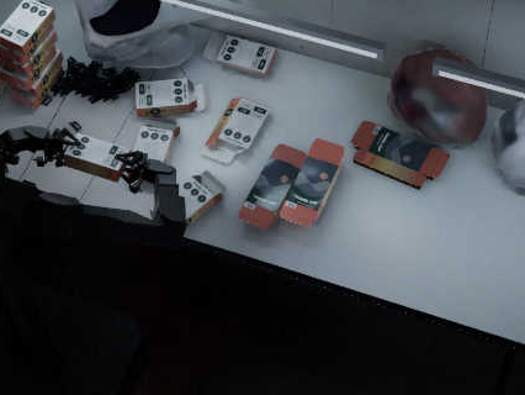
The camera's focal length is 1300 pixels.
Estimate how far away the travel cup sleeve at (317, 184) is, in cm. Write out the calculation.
Physical span ≈ 12.4 cm
Opposite edges: (298, 175), (331, 191)
Span in pixels = √((331 − 298)² + (191 − 175)²) = 37 px
Distance from the camera = focal length × physical span / span in pixels = 1300 × 12.4 / 37 = 435.7 cm
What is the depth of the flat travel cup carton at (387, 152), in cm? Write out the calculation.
Physical span ≈ 32.9 cm
Opposite edges: (352, 139), (440, 173)
Span in pixels = √((440 − 352)² + (173 − 139)²) = 94 px
Distance from the camera = focal length × physical span / span in pixels = 1300 × 32.9 / 94 = 455.0 cm
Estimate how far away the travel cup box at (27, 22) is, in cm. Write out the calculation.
Physical span ≈ 20.5 cm
Opposite edges: (7, 47), (44, 3)
Span in pixels = √((44 − 7)² + (47 − 3)²) = 57 px
Distance from the camera = focal length × physical span / span in pixels = 1300 × 20.5 / 57 = 467.5 cm
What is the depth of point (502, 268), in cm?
424.5
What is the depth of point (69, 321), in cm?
480.4
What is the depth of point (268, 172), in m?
4.44
